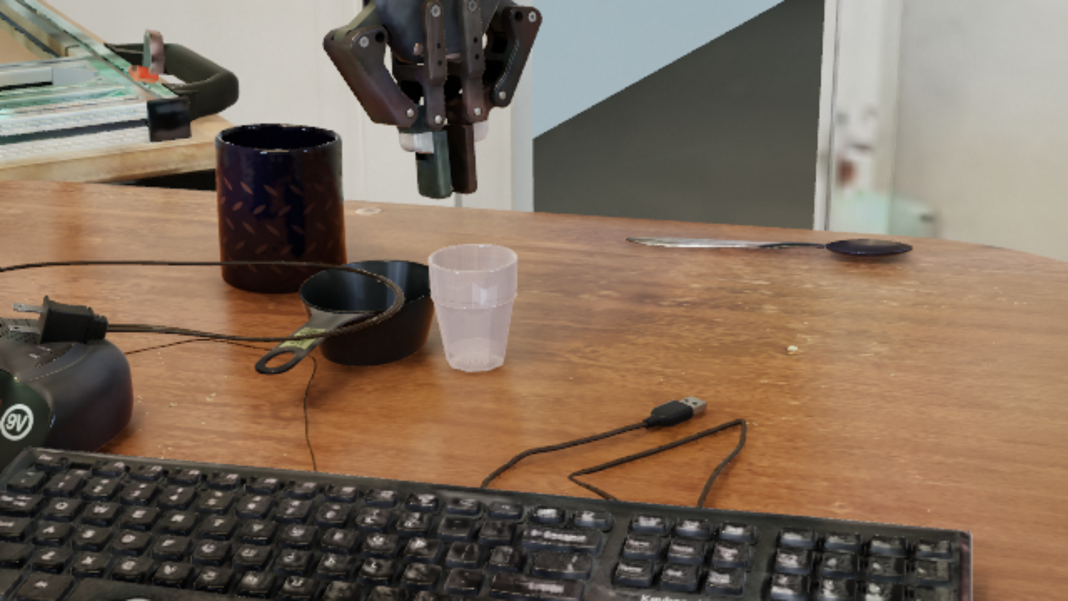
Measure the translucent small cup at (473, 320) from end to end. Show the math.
True span ≈ 7.6 cm
Opposite edges: (473, 243), (473, 372)
Apparent span = 372 - 243 = 129 px
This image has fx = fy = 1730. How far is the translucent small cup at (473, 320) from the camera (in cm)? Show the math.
Distance from the camera = focal length · true span / apparent span = 1730 · 7.6 / 129 = 101.9 cm
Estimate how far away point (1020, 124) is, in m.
2.385
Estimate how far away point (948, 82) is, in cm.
240.9
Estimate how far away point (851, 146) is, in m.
2.484
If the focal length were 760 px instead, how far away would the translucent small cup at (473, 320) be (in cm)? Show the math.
Distance from the camera = focal length · true span / apparent span = 760 · 7.6 / 129 = 44.8 cm
